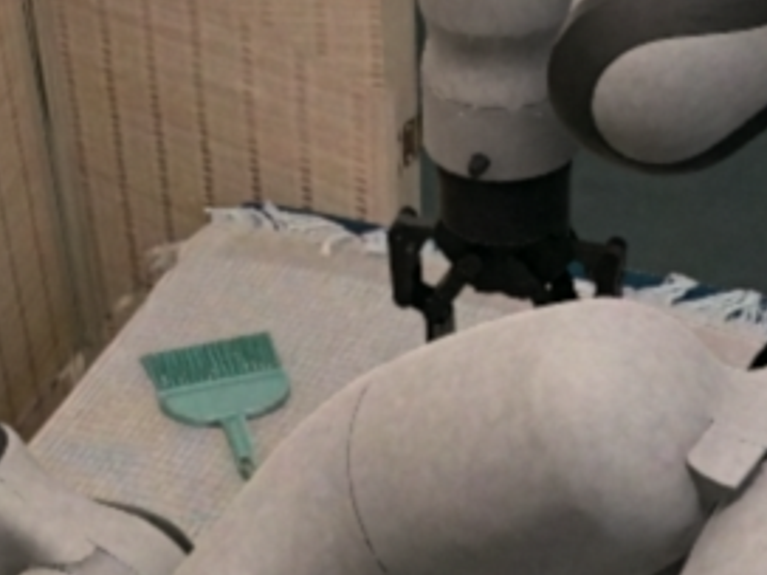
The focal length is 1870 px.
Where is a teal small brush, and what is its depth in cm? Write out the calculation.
Pixel: (263, 390)
Opposite edges: (183, 422), (290, 378)
Size in the image = sqrt((290 - 183)^2 + (422 - 378)^2) = 116 px
Real size: about 10.5 cm
Depth = focal length * real size / size in the image = 1870 * 10.5 / 116 = 169.3 cm
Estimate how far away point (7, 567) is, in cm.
89.7
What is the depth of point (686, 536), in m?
0.61
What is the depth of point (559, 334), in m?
0.62
